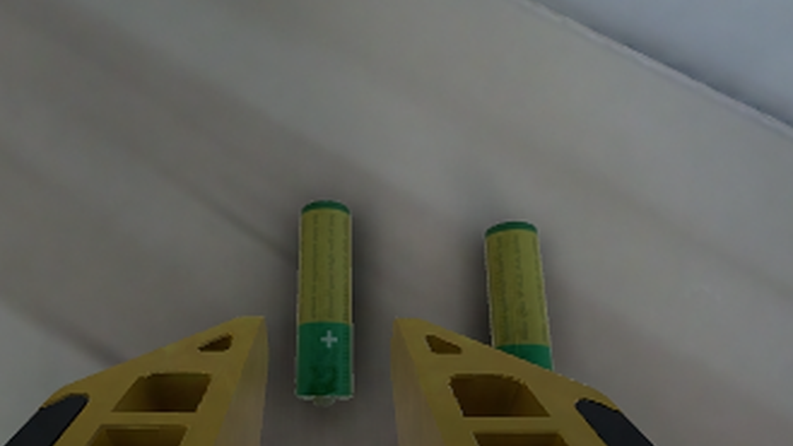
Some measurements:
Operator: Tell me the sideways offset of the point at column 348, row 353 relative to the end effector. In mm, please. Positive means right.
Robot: +5
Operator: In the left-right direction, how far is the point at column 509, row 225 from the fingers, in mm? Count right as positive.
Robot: +47
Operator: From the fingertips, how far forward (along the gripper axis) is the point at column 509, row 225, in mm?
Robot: 37
